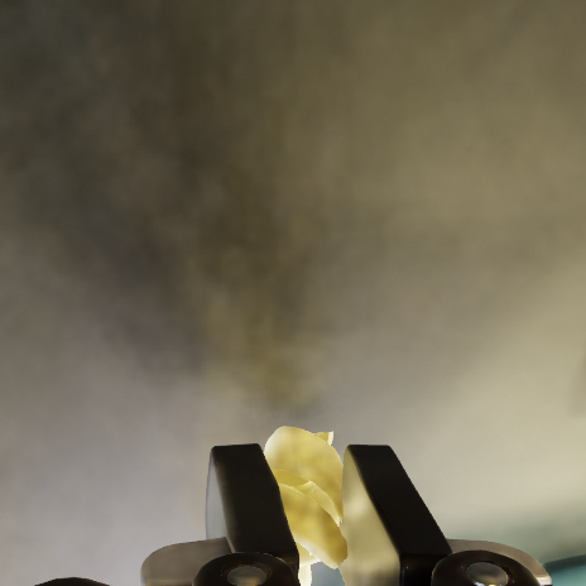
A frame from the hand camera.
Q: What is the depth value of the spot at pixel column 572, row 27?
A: Approximately 11.7 centimetres
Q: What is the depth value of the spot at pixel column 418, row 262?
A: Approximately 15.2 centimetres
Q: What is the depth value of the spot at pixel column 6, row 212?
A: Approximately 11.8 centimetres
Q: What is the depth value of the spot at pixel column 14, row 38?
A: Approximately 9.6 centimetres
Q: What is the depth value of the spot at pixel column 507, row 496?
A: Approximately 26.8 centimetres
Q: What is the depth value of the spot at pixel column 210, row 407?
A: Approximately 17.7 centimetres
